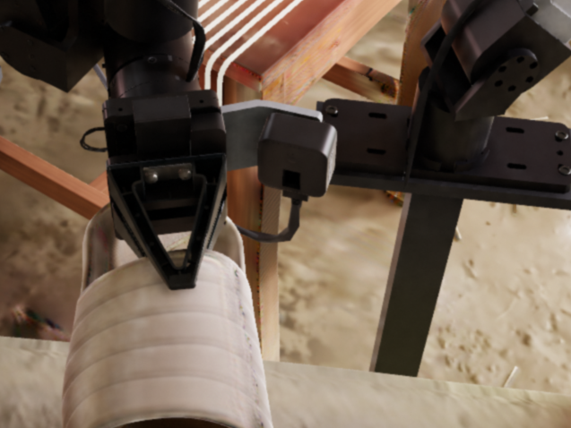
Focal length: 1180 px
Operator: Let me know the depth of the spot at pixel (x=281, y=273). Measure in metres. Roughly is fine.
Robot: 1.46
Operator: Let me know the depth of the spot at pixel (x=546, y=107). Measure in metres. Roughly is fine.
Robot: 1.70
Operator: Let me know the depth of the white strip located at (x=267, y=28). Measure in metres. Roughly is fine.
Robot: 1.01
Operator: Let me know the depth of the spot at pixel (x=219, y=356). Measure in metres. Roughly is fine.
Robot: 0.62
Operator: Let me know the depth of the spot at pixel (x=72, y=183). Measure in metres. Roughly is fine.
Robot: 1.33
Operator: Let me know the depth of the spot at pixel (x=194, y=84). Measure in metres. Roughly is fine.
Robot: 0.71
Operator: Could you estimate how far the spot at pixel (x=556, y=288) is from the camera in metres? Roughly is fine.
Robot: 1.48
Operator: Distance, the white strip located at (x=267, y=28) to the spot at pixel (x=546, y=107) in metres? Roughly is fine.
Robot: 0.79
